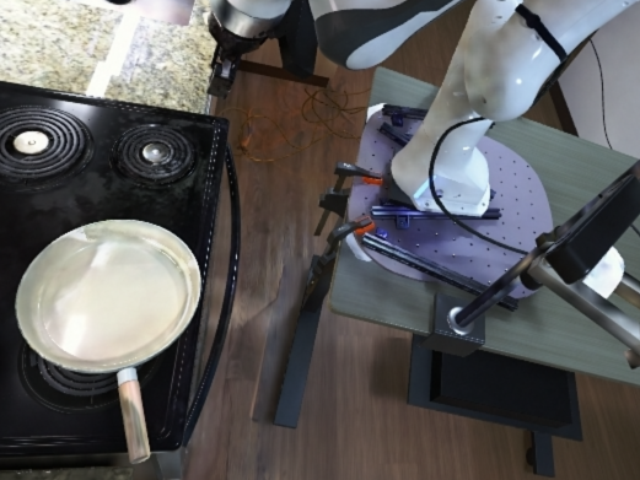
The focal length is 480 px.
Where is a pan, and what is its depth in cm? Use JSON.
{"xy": [148, 300], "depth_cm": 91.6}
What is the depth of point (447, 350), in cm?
92.2
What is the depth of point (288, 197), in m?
2.24
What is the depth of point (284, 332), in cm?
189.2
